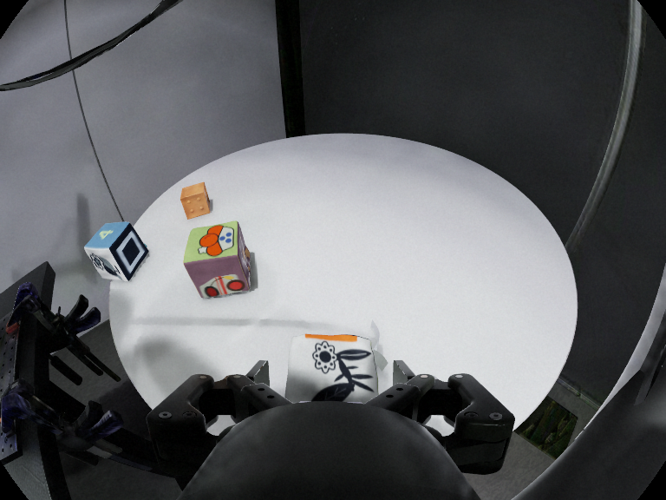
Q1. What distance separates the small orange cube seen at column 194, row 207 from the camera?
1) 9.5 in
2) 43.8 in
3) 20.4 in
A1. 3

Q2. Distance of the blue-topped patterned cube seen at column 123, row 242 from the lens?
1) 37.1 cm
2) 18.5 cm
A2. 1

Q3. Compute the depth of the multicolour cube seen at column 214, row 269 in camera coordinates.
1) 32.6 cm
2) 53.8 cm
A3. 1

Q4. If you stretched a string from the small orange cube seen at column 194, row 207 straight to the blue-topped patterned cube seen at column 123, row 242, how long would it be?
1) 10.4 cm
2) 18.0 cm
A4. 2

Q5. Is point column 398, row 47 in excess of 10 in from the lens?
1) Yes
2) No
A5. 1

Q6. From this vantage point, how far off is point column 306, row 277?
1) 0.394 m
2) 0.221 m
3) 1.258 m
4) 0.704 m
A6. 1

